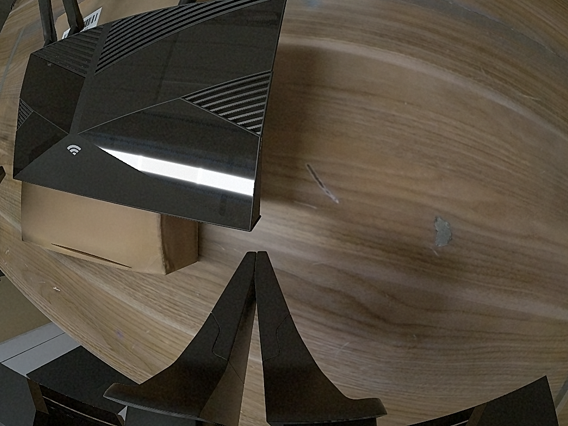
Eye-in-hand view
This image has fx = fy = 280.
Query: What's the range from the camera to the black router near (186, 136)?
A) 13.3 centimetres
B) 26.2 centimetres
C) 101.4 centimetres
D) 51.5 centimetres
Result: A)
Query: What's the range from the camera to the spot at (463, 402)?
A) 34.3 centimetres
B) 19.1 centimetres
Result: B)
Query: What's the range from the camera to the spot at (346, 157)?
A) 10.7 centimetres
B) 20.6 centimetres
Result: B)
Query: What's the range from the camera to the spot at (527, 115)?
A) 37.1 centimetres
B) 3.8 centimetres
C) 8.1 centimetres
D) 17.3 centimetres
Result: D)
